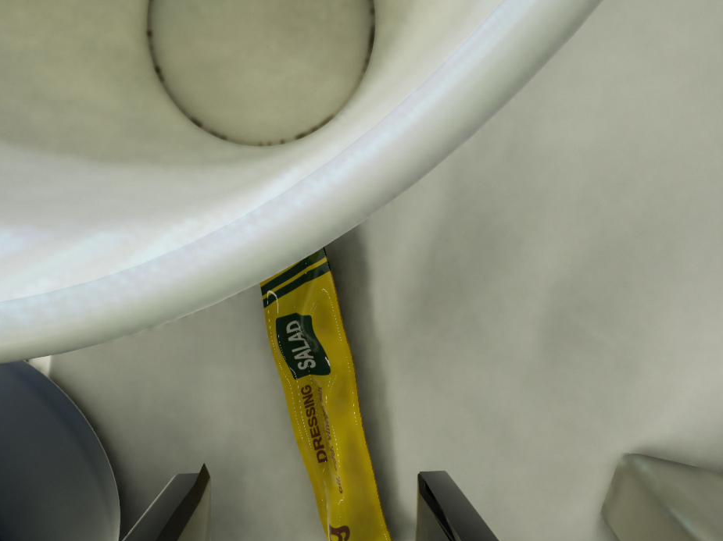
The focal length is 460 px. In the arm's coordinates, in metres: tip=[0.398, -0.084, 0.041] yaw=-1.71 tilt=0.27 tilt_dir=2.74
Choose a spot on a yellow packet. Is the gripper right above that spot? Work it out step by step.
Yellow packet: pixel (299, 343)
Where the gripper would land: (325, 412)
Error right in the image ~ -0.009 m
Error up in the image ~ 0.020 m
Image right, in the arm's axes = (cos(yaw), sin(yaw)) = (cos(-1.71), sin(-1.71)) = (-0.139, -0.990)
Image up, in the arm's axes = (-sin(yaw), cos(yaw)) = (0.990, -0.139)
Move = error right * image right + error up * image up = -0.009 * (-0.139, -0.990) + 0.020 * (0.990, -0.139) = (0.021, 0.006) m
Goal = tip + move = (0.398, -0.084) + (0.021, 0.006) = (0.419, -0.078) m
Length of the move = sqrt(0.021**2 + 0.006**2) = 0.022 m
Lined up (within 0.02 m)? 0.022 >= 0.02, so no
